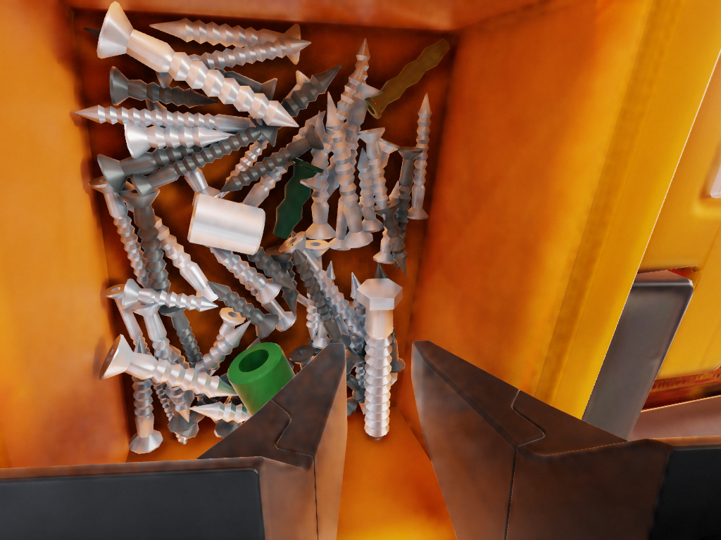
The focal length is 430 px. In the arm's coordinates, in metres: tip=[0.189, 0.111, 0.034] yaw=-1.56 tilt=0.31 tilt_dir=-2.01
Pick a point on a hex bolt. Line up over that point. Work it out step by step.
Hex bolt: pixel (379, 316)
Where the gripper would land: (355, 326)
Offset right in the picture ~ 0.004 m
Offset up in the picture ~ 0.008 m
Picture right, in the arm's axes = (cos(yaw), sin(yaw)) = (cos(-1.56), sin(-1.56)) = (0.011, -1.000)
Picture up, in the arm's axes = (-sin(yaw), cos(yaw)) = (1.000, 0.011)
Move = offset right * picture right + offset up * picture up = 0.004 * (0.011, -1.000) + 0.008 * (1.000, 0.011) = (0.008, -0.004) m
Goal = tip + move = (0.189, 0.111) + (0.008, -0.004) = (0.197, 0.107) m
Length of the move = sqrt(0.008**2 + (-0.004)**2) = 0.009 m
Lined up already (within 0.02 m)? 0.009 < 0.02, so yes
